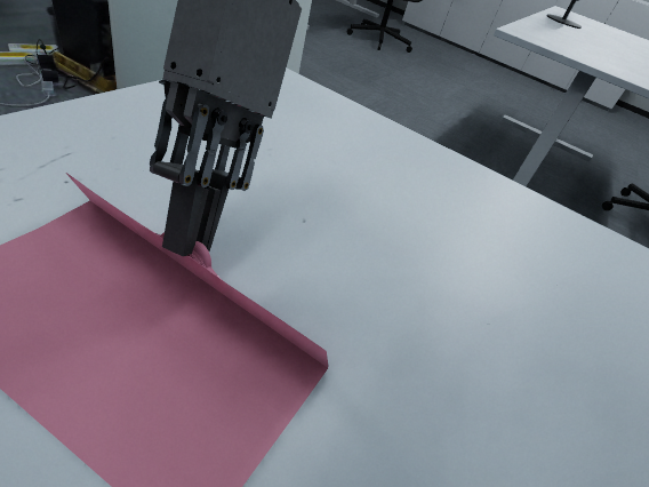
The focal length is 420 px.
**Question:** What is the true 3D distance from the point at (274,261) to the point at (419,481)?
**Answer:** about 24.1 centimeters

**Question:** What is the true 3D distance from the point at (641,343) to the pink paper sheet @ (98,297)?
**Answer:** about 57.2 centimeters

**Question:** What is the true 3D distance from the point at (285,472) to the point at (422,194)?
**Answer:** about 42.6 centimeters

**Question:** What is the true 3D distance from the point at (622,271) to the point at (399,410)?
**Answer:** about 43.5 centimeters

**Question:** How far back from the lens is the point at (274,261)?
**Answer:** about 44.4 centimeters

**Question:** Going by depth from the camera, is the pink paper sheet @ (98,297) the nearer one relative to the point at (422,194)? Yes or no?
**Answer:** yes

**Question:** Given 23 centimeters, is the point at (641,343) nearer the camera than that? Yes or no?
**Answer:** no

